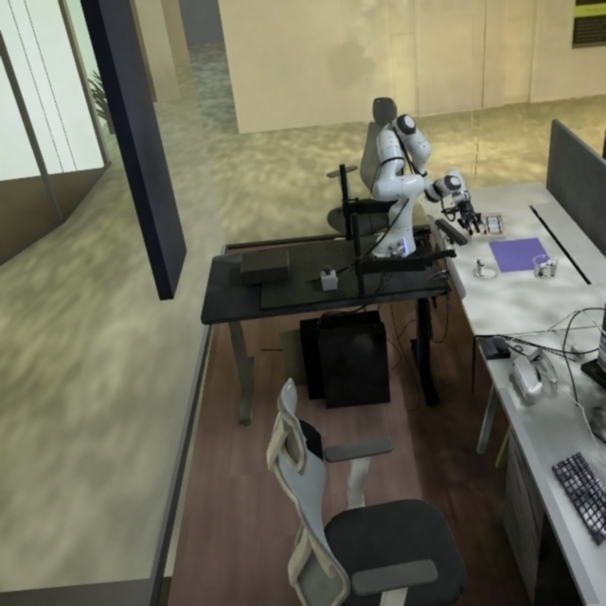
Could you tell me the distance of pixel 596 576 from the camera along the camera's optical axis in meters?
1.82

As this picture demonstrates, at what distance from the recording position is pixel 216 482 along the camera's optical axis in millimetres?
3258

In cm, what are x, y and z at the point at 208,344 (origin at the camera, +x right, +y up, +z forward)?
(-61.3, -26.8, 428.5)

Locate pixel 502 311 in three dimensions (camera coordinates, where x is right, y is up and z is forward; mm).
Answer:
(900, -36, 2973)

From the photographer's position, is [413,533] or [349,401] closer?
[413,533]

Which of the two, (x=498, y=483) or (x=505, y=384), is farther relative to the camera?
(x=498, y=483)

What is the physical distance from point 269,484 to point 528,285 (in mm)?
1572

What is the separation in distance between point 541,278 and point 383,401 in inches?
41.52

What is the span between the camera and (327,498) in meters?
3.09

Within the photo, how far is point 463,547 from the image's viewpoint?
2.78 metres

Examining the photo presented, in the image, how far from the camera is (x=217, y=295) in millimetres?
3320

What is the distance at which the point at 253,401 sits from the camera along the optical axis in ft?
12.31

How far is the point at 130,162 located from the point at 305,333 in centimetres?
124.1

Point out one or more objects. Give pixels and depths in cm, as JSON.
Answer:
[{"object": "purple mat", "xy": [514, 258], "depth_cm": 335.4}, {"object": "keyboard", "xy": [573, 468], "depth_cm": 214.1}, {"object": "power brick", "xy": [490, 352], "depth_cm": 268.0}, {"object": "dark grey box", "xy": [259, 264], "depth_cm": 335.1}]

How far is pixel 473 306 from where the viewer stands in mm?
3031

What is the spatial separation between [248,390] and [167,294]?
0.83m

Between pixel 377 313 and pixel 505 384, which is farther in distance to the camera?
pixel 377 313

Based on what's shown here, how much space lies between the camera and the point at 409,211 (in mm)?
3226
